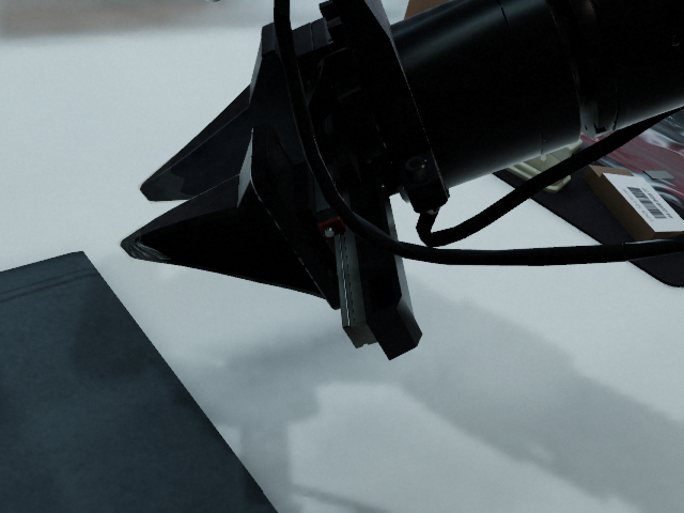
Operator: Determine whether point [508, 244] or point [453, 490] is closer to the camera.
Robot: point [453, 490]
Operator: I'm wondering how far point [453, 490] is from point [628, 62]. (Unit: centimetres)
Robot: 17.2
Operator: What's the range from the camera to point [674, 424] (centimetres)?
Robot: 31.3
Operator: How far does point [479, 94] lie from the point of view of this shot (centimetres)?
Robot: 18.2
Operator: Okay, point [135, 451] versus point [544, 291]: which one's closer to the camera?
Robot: point [135, 451]
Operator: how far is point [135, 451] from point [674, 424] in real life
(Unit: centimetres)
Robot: 25.5
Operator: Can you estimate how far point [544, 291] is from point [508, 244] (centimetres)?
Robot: 4.4
